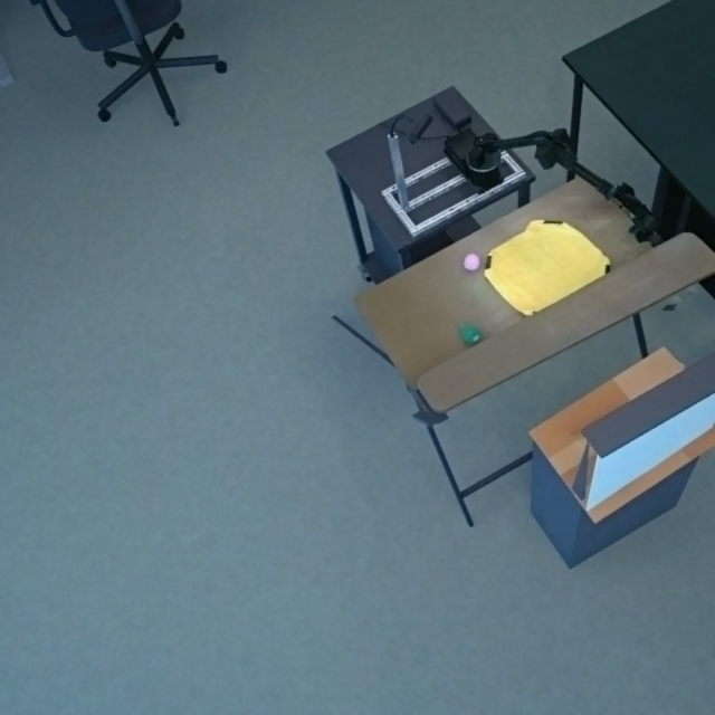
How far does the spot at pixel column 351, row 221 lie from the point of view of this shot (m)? approx. 2.93 m
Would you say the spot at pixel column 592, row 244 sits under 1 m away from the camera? no
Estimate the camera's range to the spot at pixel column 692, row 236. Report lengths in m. approx. 2.15 m
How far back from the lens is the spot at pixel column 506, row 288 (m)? approx. 2.31 m
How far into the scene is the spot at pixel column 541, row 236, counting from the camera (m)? approx. 2.38 m
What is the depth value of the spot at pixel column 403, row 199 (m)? approx. 2.44 m
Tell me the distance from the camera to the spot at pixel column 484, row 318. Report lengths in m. approx. 2.28 m
